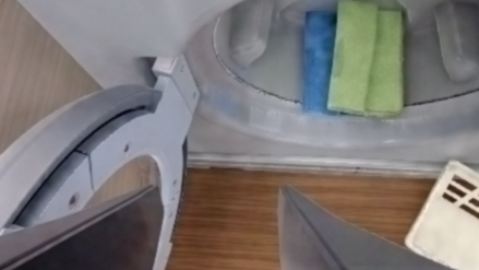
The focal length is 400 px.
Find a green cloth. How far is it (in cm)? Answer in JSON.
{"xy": [371, 85], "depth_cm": 36.4}
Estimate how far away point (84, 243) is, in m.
0.061
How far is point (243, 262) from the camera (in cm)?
43.6
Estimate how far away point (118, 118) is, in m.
0.197
